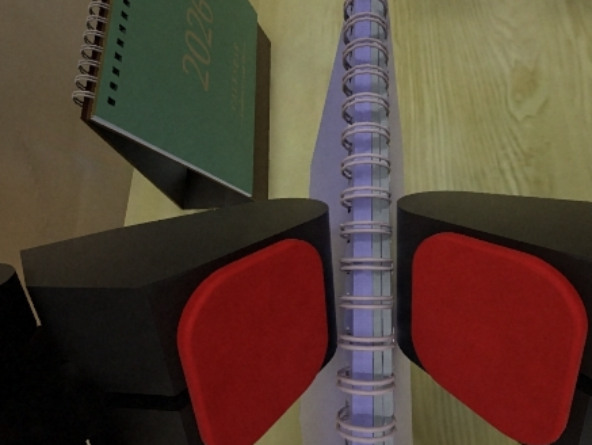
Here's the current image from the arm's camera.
Prompt: What's the camera's distance to the desk calendar @ x=197, y=115?
Response: That's 8.5 in.

Prompt: What's the camera's distance to point x=520, y=45?
Response: That's 11.4 in.

Prompt: What's the camera's distance to point x=258, y=181?
Response: That's 11.4 in.

Prompt: What's the camera's distance to point x=545, y=314?
Response: That's 1.5 in.

Prompt: What's the camera's distance to point x=170, y=330?
Response: That's 1.8 in.

